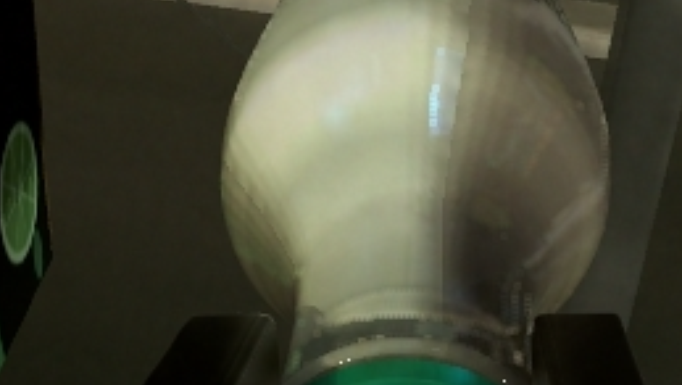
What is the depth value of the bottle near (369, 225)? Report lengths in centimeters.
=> 11.5 centimeters.
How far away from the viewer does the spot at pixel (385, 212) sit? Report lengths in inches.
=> 4.6 inches, roughly.
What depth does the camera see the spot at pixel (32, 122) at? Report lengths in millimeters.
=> It's about 249 millimeters away.
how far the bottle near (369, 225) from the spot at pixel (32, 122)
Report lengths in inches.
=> Around 5.9 inches.
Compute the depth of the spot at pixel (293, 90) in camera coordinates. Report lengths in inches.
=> Estimated at 5.2 inches.
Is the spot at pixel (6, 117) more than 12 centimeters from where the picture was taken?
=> Yes
